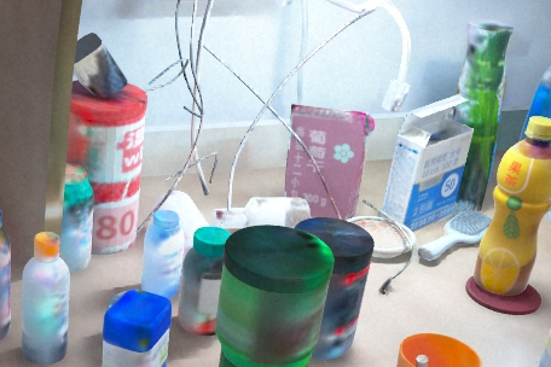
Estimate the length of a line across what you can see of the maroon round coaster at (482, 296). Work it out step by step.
Physical span ~ 8.8 cm
Opposite edges: (466, 291), (541, 302)
Span in the image = sqrt((541 - 466)**2 + (302 - 291)**2) = 76 px
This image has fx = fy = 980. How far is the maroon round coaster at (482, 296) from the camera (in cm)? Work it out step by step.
Depth = focal length * physical span / span in the image = 980 * 8.8 / 76 = 113.5 cm
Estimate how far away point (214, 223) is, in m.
1.20
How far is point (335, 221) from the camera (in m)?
1.01
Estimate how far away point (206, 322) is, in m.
1.01
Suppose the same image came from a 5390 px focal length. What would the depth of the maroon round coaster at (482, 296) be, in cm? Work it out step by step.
Depth = focal length * physical span / span in the image = 5390 * 8.8 / 76 = 624.1 cm
